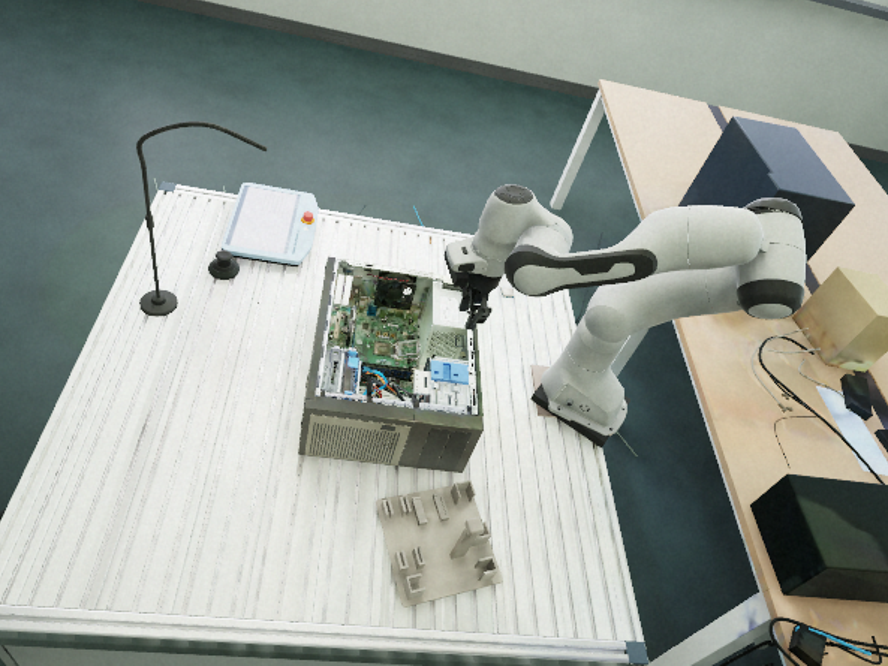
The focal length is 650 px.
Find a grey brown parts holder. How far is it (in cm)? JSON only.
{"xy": [435, 551], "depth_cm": 128.5}
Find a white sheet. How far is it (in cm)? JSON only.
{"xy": [852, 422], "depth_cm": 190.5}
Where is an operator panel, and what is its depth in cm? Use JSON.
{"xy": [280, 234], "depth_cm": 177.4}
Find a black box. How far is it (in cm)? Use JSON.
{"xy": [822, 550], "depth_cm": 137.8}
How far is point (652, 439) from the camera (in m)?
2.67
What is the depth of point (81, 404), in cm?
133.2
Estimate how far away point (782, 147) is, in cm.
205.8
